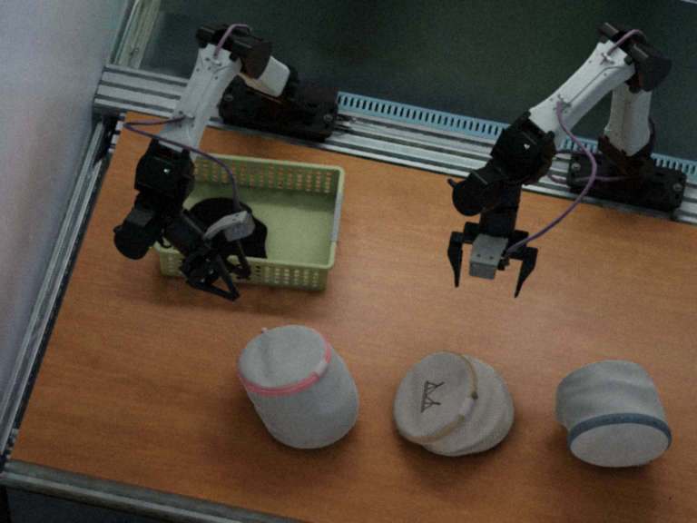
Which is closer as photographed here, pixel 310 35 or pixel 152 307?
pixel 152 307

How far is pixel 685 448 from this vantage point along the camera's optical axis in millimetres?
4229

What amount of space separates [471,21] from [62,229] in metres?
0.832

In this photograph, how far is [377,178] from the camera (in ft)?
14.755

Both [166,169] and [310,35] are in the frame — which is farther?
[310,35]

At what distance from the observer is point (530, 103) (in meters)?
4.601

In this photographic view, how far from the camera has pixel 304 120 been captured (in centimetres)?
452.2

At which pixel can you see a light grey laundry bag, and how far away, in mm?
(303,405), 4122 mm

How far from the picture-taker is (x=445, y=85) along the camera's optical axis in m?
4.616

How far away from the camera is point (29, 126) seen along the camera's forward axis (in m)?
4.100

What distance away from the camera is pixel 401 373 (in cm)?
428.7

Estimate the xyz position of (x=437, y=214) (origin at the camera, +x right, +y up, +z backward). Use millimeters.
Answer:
(152, 79, -4460)

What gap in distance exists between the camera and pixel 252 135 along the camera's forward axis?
14.896 ft

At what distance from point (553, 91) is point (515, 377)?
59.4 cm

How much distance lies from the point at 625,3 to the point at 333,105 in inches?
23.29

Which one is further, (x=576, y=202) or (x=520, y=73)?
(x=520, y=73)

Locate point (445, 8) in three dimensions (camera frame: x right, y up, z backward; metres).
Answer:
(0.173, 0.452, -4.711)

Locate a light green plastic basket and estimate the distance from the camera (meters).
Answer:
(312, 243), 4.417 meters

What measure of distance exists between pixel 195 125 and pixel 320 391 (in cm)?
46.1
